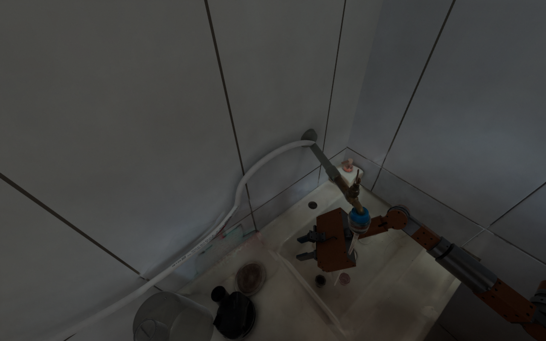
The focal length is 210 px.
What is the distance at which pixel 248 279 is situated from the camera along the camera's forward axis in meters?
0.632

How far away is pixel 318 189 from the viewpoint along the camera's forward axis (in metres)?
0.852

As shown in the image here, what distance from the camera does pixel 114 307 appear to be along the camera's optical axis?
416mm

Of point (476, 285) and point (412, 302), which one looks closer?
point (476, 285)

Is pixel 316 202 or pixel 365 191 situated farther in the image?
pixel 365 191

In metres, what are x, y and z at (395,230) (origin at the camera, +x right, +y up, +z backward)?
(0.471, -0.232, -0.816)

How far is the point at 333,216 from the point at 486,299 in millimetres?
347

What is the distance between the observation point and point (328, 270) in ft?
1.864

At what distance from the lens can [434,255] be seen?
48.4 centimetres

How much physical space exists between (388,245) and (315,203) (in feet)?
1.015

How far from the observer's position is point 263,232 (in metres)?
0.736

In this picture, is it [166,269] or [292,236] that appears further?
[292,236]

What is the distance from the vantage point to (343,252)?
533 millimetres

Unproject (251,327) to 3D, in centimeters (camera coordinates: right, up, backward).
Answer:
(-5.6, -40.4, -54.6)

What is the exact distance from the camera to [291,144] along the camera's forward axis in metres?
0.536

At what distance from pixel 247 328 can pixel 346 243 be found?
336mm

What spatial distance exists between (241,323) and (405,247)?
0.612 meters

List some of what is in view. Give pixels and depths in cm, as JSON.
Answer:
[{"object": "water pipe", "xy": [335, 174], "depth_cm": 49.7}, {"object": "tap filter", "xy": [362, 222], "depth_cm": 43.1}, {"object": "round shallow disc", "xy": [246, 281], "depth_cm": 62.7}, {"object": "white hose", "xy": [83, 325], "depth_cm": 38.8}]
